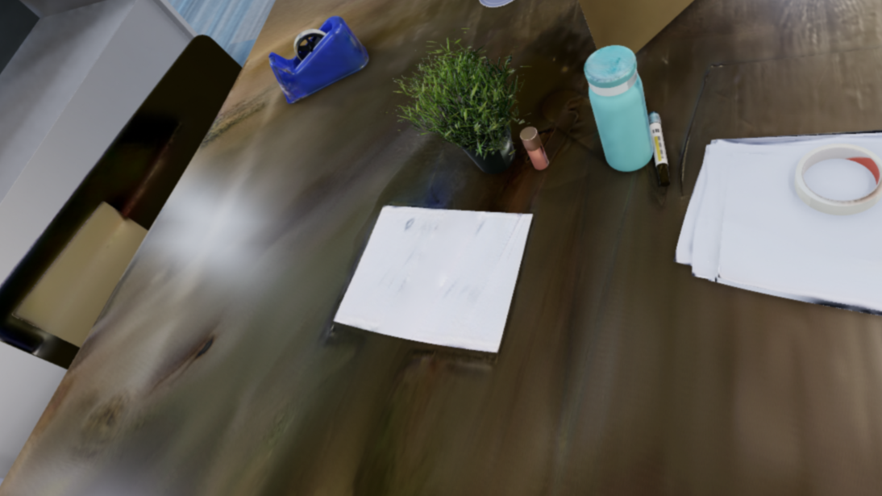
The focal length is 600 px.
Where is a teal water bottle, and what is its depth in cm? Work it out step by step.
Position in the image: (624, 101)
Edges: (598, 129), (647, 116)
Apparent size = √((647 − 598)² + (129 − 116)²) = 51 px
True size ≈ 6.7 cm
Distance from the camera = focal length × true size ÷ apparent size = 600 × 6.7 ÷ 51 = 78.8 cm
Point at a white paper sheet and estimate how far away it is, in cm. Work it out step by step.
Position in the image: (422, 291)
Edges: (414, 340), (447, 209)
Apparent size = √((447 − 414)² + (340 − 209)²) = 135 px
True size ≈ 22.4 cm
Distance from the camera = focal length × true size ÷ apparent size = 600 × 22.4 ÷ 135 = 99.6 cm
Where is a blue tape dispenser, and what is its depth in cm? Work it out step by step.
Position in the image: (344, 60)
Edges: (276, 78), (357, 37)
Apparent size = √((357 − 276)² + (78 − 37)²) = 91 px
True size ≈ 19.4 cm
Distance from the camera = focal length × true size ÷ apparent size = 600 × 19.4 ÷ 91 = 127.9 cm
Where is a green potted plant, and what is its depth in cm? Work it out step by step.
Position in the image: (487, 136)
Edges: (411, 81), (518, 120)
Apparent size = √((518 − 411)² + (120 − 81)²) = 114 px
True size ≈ 16.7 cm
Distance from the camera = focal length × true size ÷ apparent size = 600 × 16.7 ÷ 114 = 87.9 cm
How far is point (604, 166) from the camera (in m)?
0.918
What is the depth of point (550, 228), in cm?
89.7
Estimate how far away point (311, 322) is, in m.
0.982
